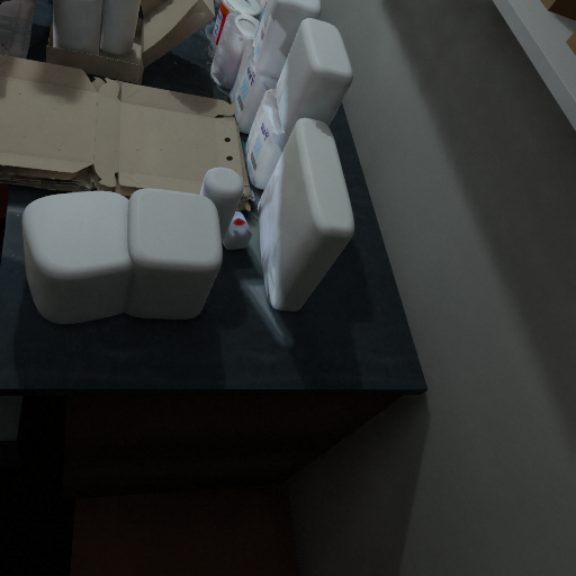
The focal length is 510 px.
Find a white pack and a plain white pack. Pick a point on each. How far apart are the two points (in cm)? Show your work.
White pack: at (306, 72), depth ≈ 108.9 cm
Plain white pack: at (320, 234), depth ≈ 95.3 cm
Difference across the image ≈ 35.8 cm
Depth difference = 108.9 - 95.3 = 13.6 cm
Distance = sqrt(difference across the image^2 + depth difference^2) = sqrt(35.8^2 + 13.6^2) = 38.3 cm
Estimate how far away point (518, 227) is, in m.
1.01
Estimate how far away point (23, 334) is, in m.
0.94
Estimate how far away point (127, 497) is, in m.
1.76
